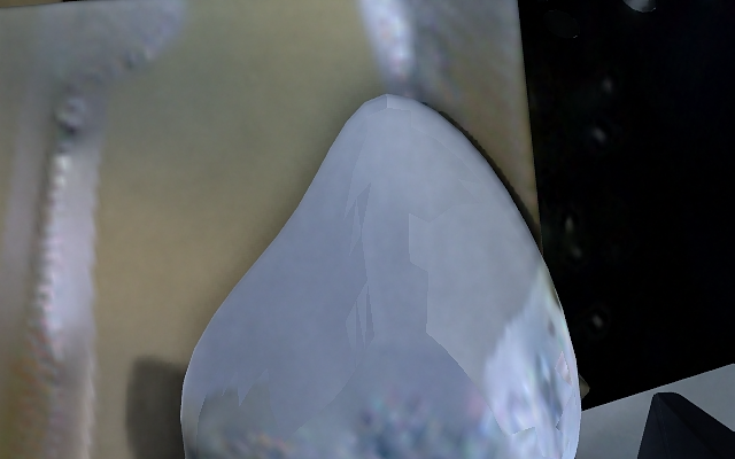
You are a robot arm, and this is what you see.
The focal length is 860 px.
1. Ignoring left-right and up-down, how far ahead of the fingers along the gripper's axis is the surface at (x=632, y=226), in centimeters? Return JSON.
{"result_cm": 30.6}
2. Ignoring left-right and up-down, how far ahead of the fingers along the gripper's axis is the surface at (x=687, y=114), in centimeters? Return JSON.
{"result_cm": 32.7}
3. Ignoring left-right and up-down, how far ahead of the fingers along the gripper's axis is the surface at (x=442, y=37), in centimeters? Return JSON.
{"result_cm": 5.0}
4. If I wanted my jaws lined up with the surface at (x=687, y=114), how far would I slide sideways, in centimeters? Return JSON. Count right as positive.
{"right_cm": 17.8}
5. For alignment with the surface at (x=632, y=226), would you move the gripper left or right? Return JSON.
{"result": "right"}
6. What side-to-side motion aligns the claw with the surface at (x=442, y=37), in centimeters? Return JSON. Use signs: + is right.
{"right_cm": 1.9}
